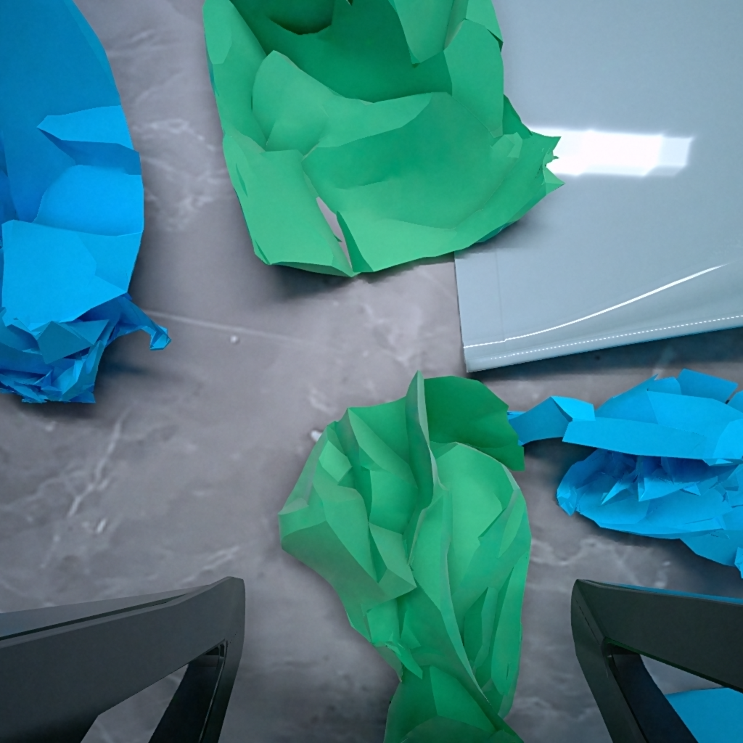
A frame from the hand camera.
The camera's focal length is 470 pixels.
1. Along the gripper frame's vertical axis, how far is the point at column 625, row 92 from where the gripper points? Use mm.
up by 121 mm
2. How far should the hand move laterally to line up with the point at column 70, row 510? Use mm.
left by 88 mm
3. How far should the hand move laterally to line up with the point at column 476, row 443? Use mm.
right by 16 mm
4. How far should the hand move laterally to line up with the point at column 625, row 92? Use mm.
right by 56 mm
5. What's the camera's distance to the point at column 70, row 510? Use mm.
124 mm
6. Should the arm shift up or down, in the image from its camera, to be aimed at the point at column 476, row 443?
up
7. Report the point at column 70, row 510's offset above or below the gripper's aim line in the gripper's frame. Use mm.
up by 13 mm
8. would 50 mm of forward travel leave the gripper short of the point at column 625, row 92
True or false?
false
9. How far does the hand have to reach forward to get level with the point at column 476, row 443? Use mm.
13 mm
